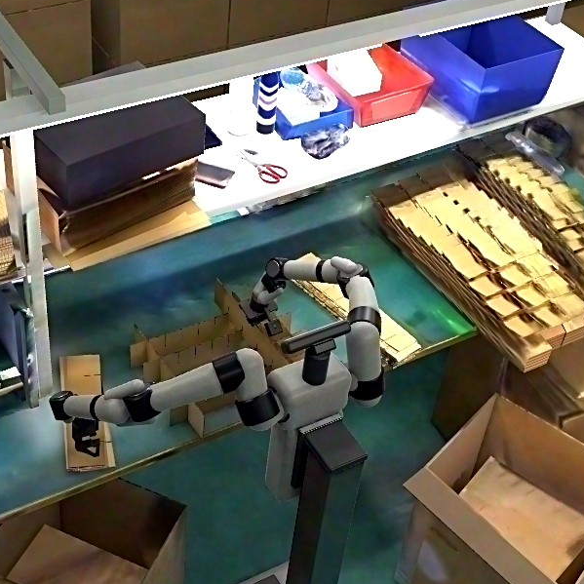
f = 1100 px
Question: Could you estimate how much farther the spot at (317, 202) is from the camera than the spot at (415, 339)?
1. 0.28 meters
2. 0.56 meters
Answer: 2

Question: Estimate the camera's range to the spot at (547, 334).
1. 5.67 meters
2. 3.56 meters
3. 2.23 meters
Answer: 2

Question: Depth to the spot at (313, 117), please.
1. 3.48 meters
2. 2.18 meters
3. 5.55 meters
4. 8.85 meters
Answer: 1

